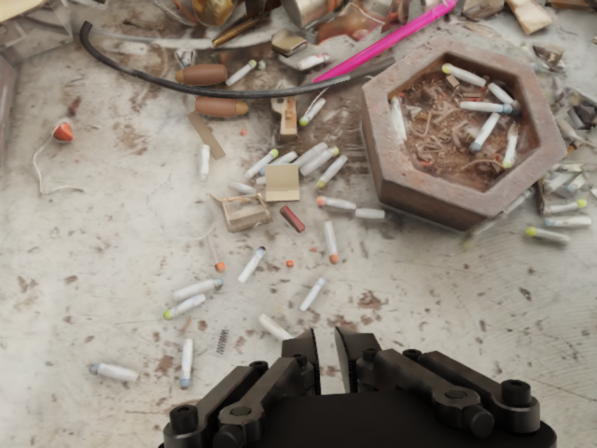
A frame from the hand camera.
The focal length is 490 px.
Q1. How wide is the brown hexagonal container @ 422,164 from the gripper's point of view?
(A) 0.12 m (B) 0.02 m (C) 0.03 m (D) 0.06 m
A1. (A)

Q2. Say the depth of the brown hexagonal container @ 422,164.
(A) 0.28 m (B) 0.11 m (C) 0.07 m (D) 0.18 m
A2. (A)

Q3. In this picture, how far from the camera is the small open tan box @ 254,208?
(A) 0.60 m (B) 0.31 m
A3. (B)

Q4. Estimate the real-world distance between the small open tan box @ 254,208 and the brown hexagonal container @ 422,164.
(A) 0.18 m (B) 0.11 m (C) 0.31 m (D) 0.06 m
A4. (B)

